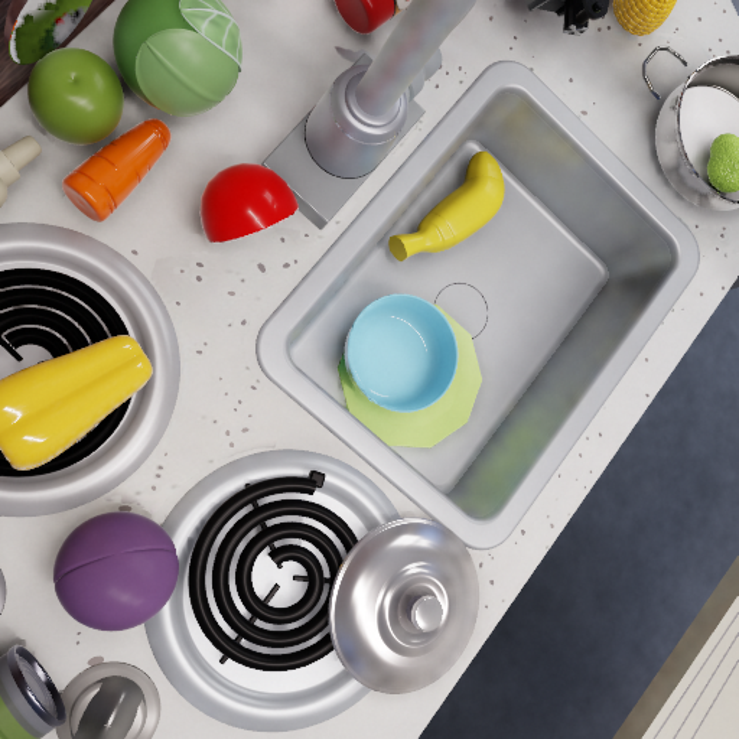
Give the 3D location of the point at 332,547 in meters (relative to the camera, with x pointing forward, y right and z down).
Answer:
(0.442, -0.020, 0.097)

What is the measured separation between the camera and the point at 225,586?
42.5 cm

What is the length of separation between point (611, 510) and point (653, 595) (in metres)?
0.130

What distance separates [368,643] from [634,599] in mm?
757

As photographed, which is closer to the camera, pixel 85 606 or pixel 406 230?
pixel 85 606

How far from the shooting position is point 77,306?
41.9 cm

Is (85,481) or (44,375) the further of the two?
(85,481)

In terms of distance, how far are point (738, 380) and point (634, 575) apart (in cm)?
31.9

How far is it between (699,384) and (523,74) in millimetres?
753

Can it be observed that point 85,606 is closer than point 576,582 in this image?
Yes

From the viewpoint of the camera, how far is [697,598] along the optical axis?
111.1 centimetres

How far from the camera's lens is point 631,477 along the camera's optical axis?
3.601ft

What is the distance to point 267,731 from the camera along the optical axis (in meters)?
0.439

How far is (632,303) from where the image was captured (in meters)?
0.542

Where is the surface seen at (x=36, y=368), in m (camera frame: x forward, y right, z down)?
(0.379, -0.155, 0.000)

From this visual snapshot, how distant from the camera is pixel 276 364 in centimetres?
45.6

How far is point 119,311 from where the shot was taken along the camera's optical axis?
17.16 inches
